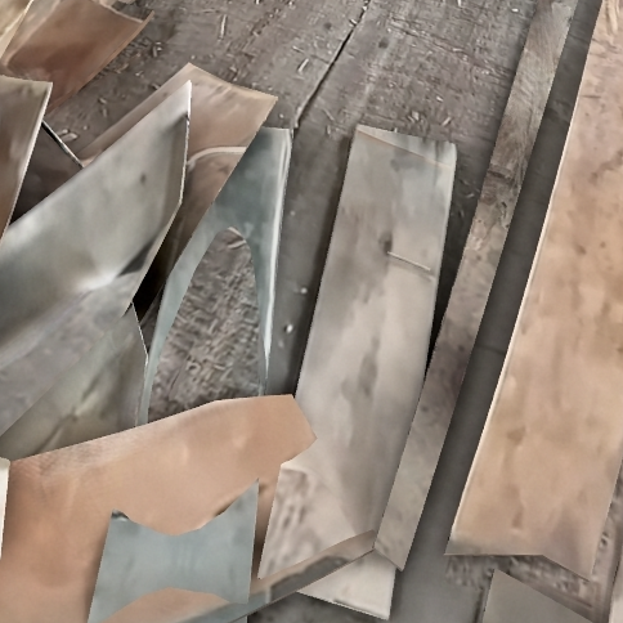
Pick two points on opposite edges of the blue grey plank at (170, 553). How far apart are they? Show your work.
Real size ~ 7.4 cm
Edge pixels: (100, 566), (253, 540)
Apparent size = sqrt((253 - 100)**2 + (566 - 540)**2) = 155 px
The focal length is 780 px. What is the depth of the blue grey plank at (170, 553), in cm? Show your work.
Distance = focal length * real size / apparent size = 780 * 7.4 / 155 = 37.2 cm
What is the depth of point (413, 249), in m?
0.518
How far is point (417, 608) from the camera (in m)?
0.388
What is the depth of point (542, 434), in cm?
44.1
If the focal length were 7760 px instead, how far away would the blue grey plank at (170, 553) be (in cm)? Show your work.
Distance = focal length * real size / apparent size = 7760 * 7.4 / 155 = 370.5 cm
